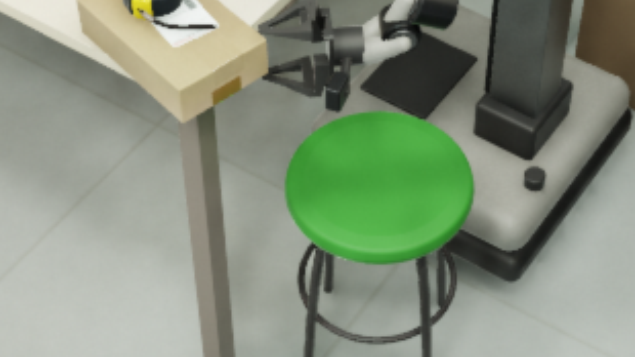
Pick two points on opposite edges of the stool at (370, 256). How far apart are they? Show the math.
Real span ~ 38.4 cm
Edge pixels: (360, 342), (388, 110)
Span in the image = sqrt((388 - 360)**2 + (342 - 110)**2) = 234 px
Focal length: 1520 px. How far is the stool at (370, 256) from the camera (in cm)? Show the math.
Distance from the camera = focal length * real span / span in the image = 1520 * 38.4 / 234 = 249.4 cm
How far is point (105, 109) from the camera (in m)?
3.094
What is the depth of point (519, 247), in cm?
275.0
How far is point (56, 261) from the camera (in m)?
2.821
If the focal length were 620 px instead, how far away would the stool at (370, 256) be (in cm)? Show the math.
Distance from the camera = focal length * real span / span in the image = 620 * 38.4 / 234 = 101.7 cm
